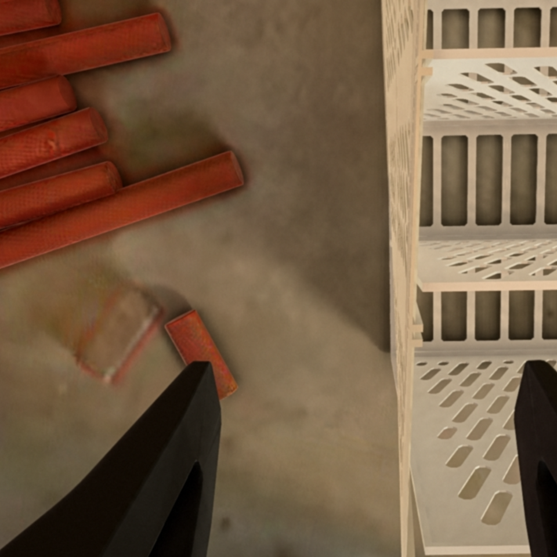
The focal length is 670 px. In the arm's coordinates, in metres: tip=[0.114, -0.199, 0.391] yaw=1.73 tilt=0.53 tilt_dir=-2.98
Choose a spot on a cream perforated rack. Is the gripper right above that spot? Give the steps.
Cream perforated rack: at (401, 63)
Where the gripper would land: (362, 215)
Error right in the image ~ 0.015 m
Error up in the image ~ 0.077 m
Image right, in the arm's axes = (cos(yaw), sin(yaw)) = (cos(1.73), sin(1.73)) = (-0.159, 0.987)
Image up, in the arm's axes = (-sin(yaw), cos(yaw)) = (-0.987, -0.159)
Move = error right * image right + error up * image up = 0.015 * (-0.159, 0.987) + 0.077 * (-0.987, -0.159) = (-0.078, 0.003) m
Goal = tip + move = (0.114, -0.199) + (-0.078, 0.003) = (0.036, -0.196) m
Length of the move = sqrt((-0.078)**2 + 0.003**2) = 0.078 m
Lined up (within 0.02 m)? 0.078 >= 0.02, so no
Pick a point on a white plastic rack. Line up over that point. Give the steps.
White plastic rack: at (449, 526)
Where the gripper would land: (362, 215)
Error right in the image ~ 0.030 m
Error up in the image ~ -0.096 m
Image right, in the arm's axes = (cos(yaw), sin(yaw)) = (cos(1.73), sin(1.73)) = (-0.159, 0.987)
Image up, in the arm's axes = (-sin(yaw), cos(yaw)) = (-0.987, -0.159)
Move = error right * image right + error up * image up = 0.030 * (-0.159, 0.987) + (-0.096) * (-0.987, -0.159) = (0.090, 0.045) m
Goal = tip + move = (0.114, -0.199) + (0.090, 0.045) = (0.204, -0.154) m
Length of the move = sqrt(0.090**2 + 0.045**2) = 0.101 m
Lined up already (within 0.02 m)? 0.101 >= 0.02, so no
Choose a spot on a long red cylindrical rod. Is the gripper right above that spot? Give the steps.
Long red cylindrical rod: at (2, 242)
Where the gripper would land: (362, 215)
Error right in the image ~ -0.245 m
Error up in the image ~ -0.016 m
Image right, in the arm's axes = (cos(yaw), sin(yaw)) = (cos(1.73), sin(1.73)) = (-0.159, 0.987)
Image up, in the arm's axes = (-sin(yaw), cos(yaw)) = (-0.987, -0.159)
Move = error right * image right + error up * image up = -0.245 * (-0.159, 0.987) + (-0.016) * (-0.987, -0.159) = (0.055, -0.239) m
Goal = tip + move = (0.114, -0.199) + (0.055, -0.239) = (0.169, -0.438) m
Length of the move = sqrt(0.055**2 + (-0.239)**2) = 0.245 m
Lined up (within 0.02 m)? 0.245 >= 0.02, so no
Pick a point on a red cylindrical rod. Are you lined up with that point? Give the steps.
Red cylindrical rod: at (25, 109)
Where the gripper would land: (362, 215)
Error right in the image ~ -0.222 m
Error up in the image ~ 0.072 m
Image right, in the arm's axes = (cos(yaw), sin(yaw)) = (cos(1.73), sin(1.73)) = (-0.159, 0.987)
Image up, in the arm's axes = (-sin(yaw), cos(yaw)) = (-0.987, -0.159)
Move = error right * image right + error up * image up = -0.222 * (-0.159, 0.987) + 0.072 * (-0.987, -0.159) = (-0.036, -0.231) m
Goal = tip + move = (0.114, -0.199) + (-0.036, -0.231) = (0.078, -0.430) m
Length of the move = sqrt((-0.036)**2 + (-0.231)**2) = 0.234 m
Lined up (within 0.02 m)? 0.234 >= 0.02, so no
